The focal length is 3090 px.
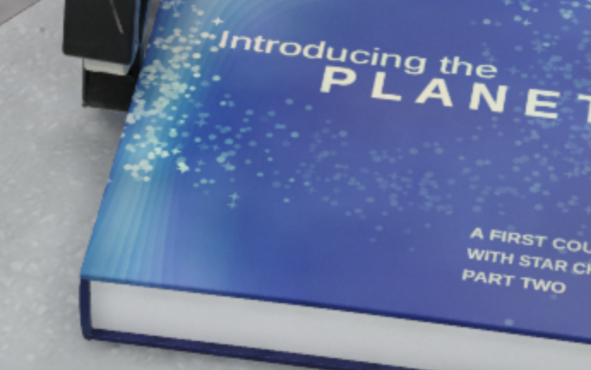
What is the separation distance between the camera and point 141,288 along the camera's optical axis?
43.99 inches

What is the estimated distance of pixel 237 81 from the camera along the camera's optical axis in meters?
1.189

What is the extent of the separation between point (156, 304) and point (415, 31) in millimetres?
168

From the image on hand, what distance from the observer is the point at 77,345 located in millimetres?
1134

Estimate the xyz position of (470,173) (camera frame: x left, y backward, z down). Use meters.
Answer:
(-0.065, -1.153, -0.004)

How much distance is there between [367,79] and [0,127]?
0.148 metres

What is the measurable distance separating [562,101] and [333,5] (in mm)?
104

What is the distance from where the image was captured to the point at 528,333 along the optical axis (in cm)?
109.6

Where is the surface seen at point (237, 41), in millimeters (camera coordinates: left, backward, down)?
(23, -1206, -56)

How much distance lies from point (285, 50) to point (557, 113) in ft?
0.360

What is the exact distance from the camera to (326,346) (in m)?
1.123

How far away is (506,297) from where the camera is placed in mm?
1107

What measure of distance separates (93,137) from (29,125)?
2.6 centimetres

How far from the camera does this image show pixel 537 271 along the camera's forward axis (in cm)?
111.6

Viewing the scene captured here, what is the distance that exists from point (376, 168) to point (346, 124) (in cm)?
2.7

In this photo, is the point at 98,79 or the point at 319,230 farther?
the point at 98,79

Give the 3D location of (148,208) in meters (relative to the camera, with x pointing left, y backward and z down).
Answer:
(0.054, -1.137, 0.009)

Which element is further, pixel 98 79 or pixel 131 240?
pixel 98 79

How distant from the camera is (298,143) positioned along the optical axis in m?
1.164

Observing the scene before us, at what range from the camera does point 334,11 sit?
1220 millimetres
